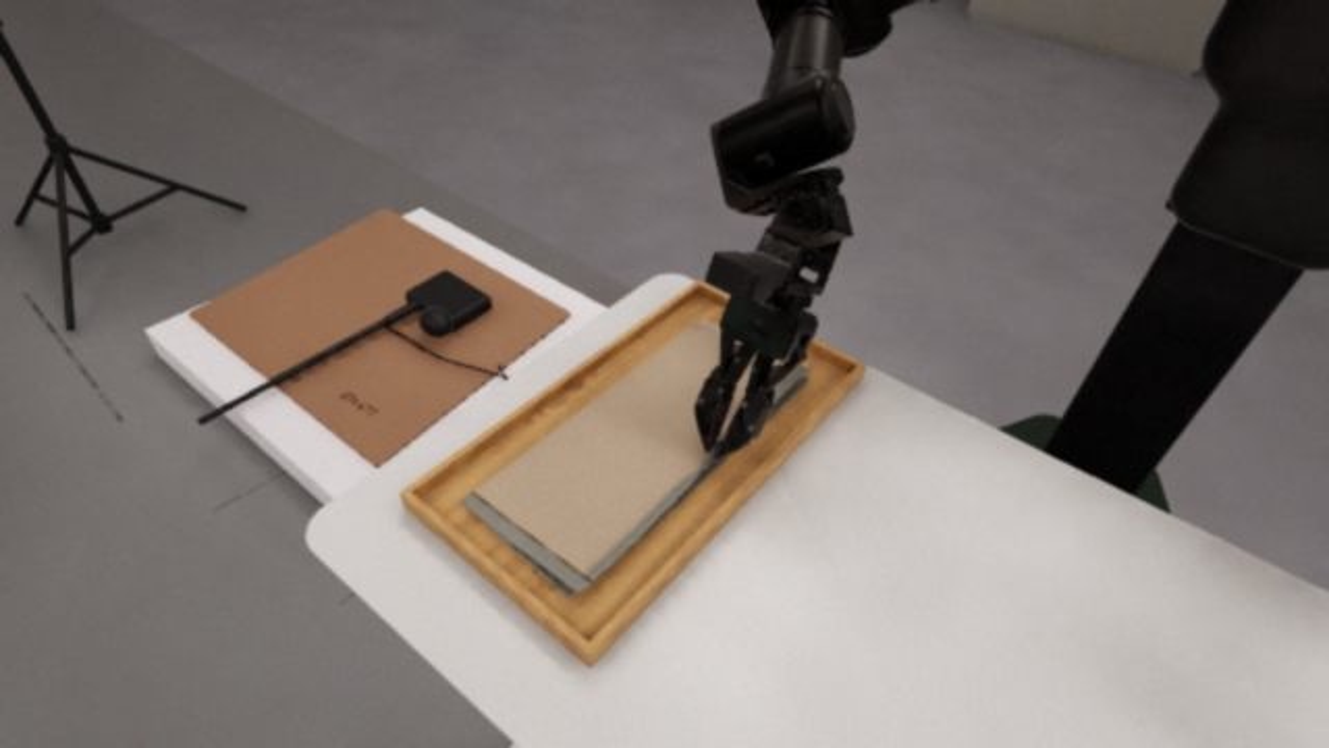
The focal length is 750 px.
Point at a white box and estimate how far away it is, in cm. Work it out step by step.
Pixel: (300, 451)
Endpoints: (279, 465), (318, 421)
Size in pixels = √((318 − 279)² + (465 − 421)²) = 59 px
Actual size ≈ 13.0 cm
Depth = focal length × actual size ÷ size in pixels = 750 × 13.0 ÷ 59 = 165.3 cm
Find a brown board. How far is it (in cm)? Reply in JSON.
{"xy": [397, 387], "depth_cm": 183.9}
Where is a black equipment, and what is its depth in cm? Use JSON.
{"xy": [464, 304], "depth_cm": 200.2}
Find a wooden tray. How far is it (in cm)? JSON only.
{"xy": [677, 559], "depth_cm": 70.5}
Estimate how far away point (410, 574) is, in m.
0.710
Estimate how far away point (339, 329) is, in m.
1.985
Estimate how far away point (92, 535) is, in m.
1.625
